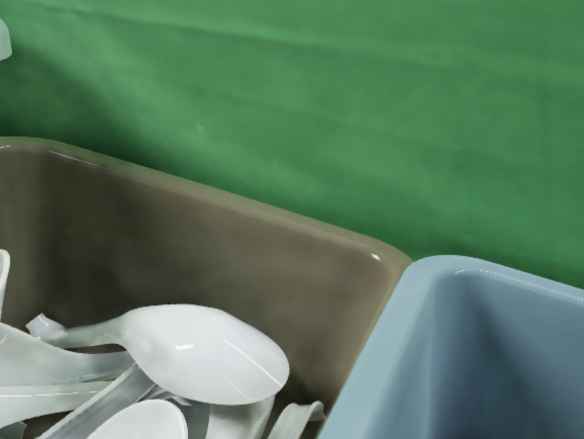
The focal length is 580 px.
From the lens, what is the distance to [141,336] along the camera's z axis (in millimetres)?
226

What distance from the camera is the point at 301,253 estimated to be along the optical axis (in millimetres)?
264

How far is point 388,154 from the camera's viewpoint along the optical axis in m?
0.264

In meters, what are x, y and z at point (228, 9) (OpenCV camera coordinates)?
(-0.027, -0.093, 0.270)

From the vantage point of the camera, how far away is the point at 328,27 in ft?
0.835

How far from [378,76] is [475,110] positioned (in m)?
0.045

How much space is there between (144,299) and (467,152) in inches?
6.74

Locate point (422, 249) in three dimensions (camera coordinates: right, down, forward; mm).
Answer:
(64, 15, 274)

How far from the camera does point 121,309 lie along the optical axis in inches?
11.92

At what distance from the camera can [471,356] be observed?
246 mm

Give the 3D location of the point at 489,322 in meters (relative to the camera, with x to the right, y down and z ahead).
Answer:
(0.086, 0.045, 0.242)

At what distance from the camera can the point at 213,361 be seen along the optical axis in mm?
207

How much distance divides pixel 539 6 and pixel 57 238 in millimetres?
248

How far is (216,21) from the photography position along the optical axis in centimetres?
27.4

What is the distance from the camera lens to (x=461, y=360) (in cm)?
24.6

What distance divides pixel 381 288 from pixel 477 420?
0.255ft

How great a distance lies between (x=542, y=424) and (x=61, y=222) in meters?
0.250
